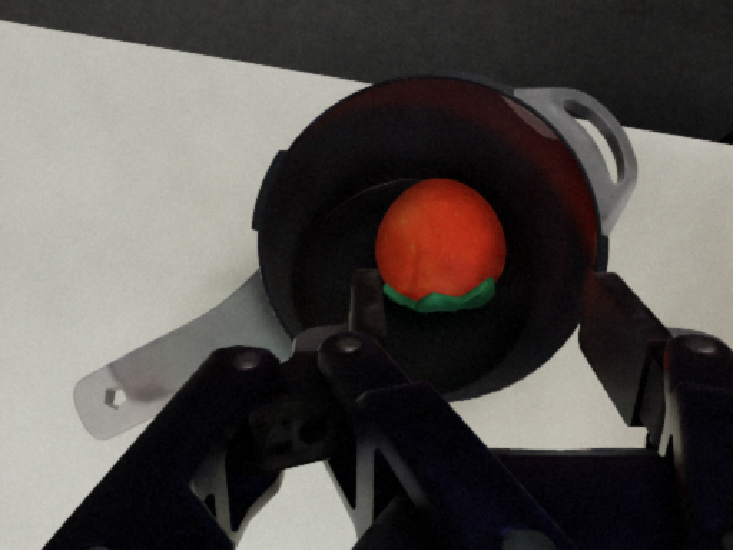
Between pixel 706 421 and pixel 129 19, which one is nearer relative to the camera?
pixel 706 421

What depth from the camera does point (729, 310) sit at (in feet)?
1.007

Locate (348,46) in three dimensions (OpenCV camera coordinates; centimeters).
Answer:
(-3.2, -40.7, 119.2)

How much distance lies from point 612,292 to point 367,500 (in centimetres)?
7.9

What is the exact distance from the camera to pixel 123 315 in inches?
11.88

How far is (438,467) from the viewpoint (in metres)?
0.086

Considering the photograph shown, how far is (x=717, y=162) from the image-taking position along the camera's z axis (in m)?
0.322

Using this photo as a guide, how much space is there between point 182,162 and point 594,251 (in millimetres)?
194

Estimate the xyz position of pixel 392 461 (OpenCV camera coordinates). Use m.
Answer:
(0.004, 0.026, 0.093)

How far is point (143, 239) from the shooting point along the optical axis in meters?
0.309

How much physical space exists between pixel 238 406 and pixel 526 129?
0.568 ft

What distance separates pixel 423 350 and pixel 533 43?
1.043 meters

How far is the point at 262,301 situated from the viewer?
22.9 cm

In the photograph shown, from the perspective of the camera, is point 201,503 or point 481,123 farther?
point 481,123

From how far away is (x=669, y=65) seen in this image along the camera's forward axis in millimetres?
1195

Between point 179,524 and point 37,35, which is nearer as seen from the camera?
point 179,524

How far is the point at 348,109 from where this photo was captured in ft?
0.785

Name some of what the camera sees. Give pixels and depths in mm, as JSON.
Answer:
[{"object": "round red-orange toy", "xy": [440, 271], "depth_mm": 253}]
